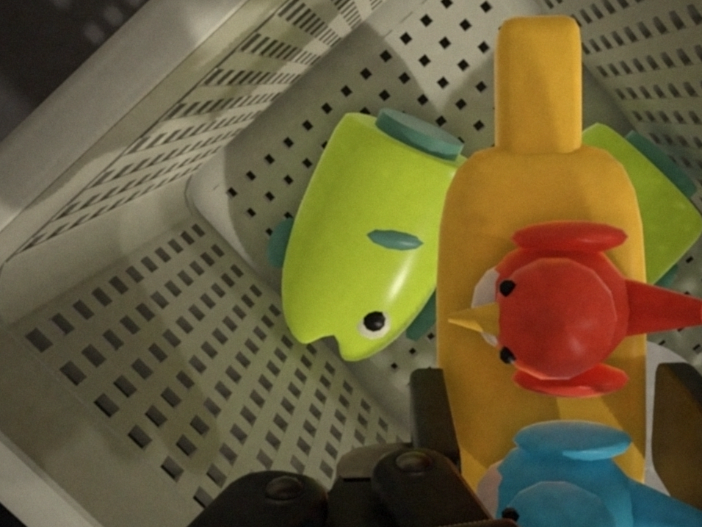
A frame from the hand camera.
### Which is further into the scene, point x=566, y=98 or the yellow-green fish toy at pixel x=363, y=187?
yellow-green fish toy at pixel x=363, y=187

### What's farther from the viewpoint: point x=278, y=227 or point x=622, y=414?
point x=278, y=227

### which is nearer, point x=258, y=448 or point x=463, y=184
point x=463, y=184

### Which sits in front relative to the camera, point x=63, y=341 or point x=414, y=24?
point x=63, y=341

### Compute the norm of the vector from point x=278, y=227 to point x=258, y=448. Report lengths in centimetres. Roughly is fine.
7

